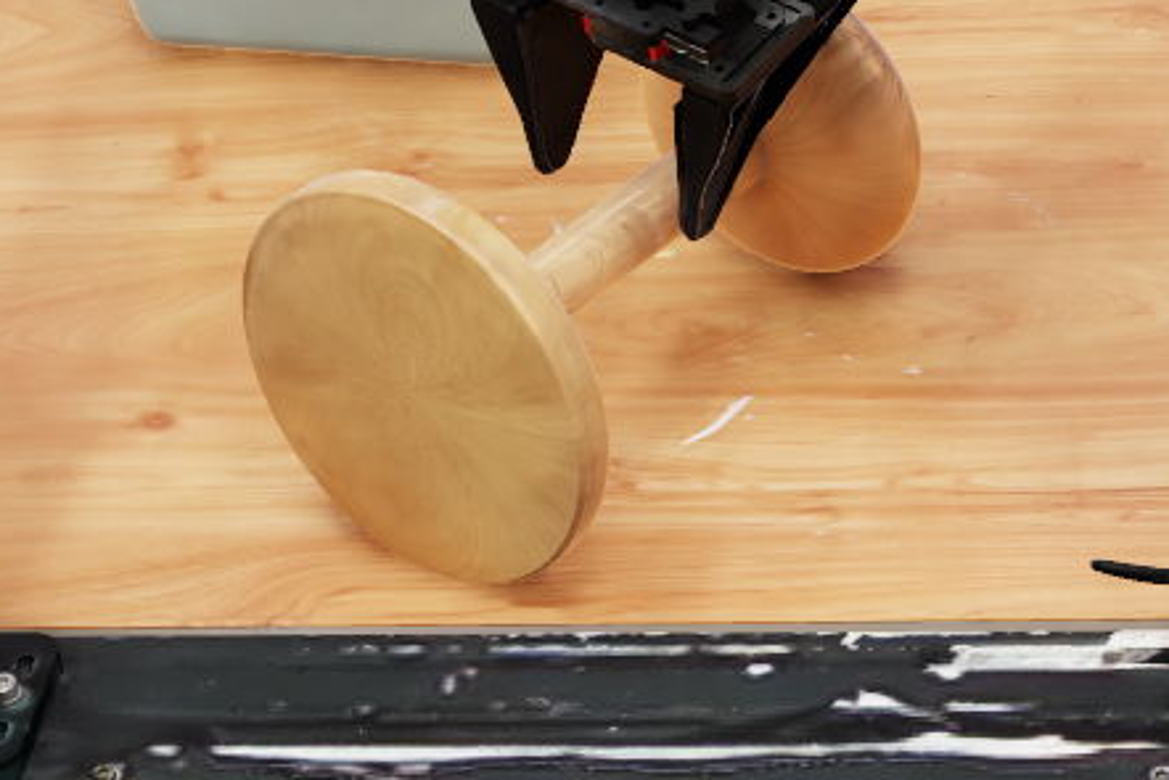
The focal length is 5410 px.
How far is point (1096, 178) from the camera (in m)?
1.999
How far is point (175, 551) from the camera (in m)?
1.897
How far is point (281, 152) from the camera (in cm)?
209.6
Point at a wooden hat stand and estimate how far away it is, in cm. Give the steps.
Position in the image: (421, 437)
Endpoints: (457, 198), (576, 541)
Apparent size = sqrt((576 - 457)^2 + (541 - 198)^2) = 363 px
Actual size: about 12.3 cm
Depth = focal length * actual size / apparent size = 5410 * 12.3 / 363 = 183.3 cm
